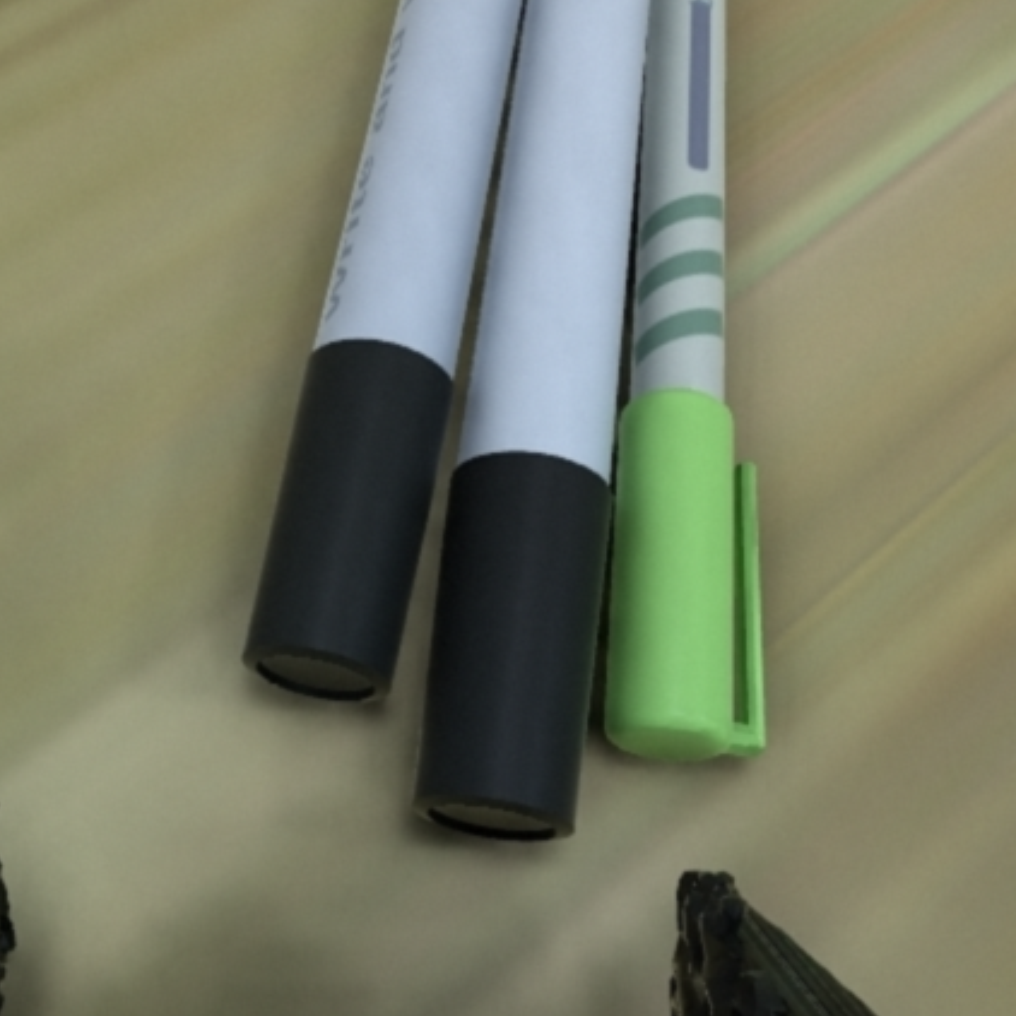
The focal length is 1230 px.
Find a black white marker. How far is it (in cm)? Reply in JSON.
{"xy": [569, 268], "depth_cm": 13.8}
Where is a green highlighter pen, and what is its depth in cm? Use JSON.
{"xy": [692, 13], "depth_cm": 16.5}
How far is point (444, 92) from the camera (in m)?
0.152
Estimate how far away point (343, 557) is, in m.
0.122
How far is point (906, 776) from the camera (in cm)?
12.7
